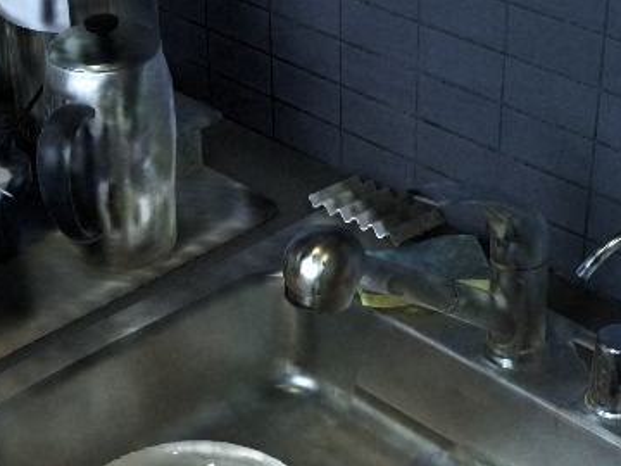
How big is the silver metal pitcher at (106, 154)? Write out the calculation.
True size ≈ 23.7 cm
Edges: (106, 14), (106, 270)
Size in the image = 270 - 14 = 256 px
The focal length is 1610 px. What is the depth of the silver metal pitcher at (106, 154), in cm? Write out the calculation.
Depth = focal length * true size / size in the image = 1610 * 23.7 / 256 = 149.1 cm
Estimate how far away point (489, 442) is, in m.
1.362
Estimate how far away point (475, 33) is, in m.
1.395
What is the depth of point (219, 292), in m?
1.457
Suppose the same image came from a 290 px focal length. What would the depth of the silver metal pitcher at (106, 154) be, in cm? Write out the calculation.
Depth = focal length * true size / size in the image = 290 * 23.7 / 256 = 26.8 cm
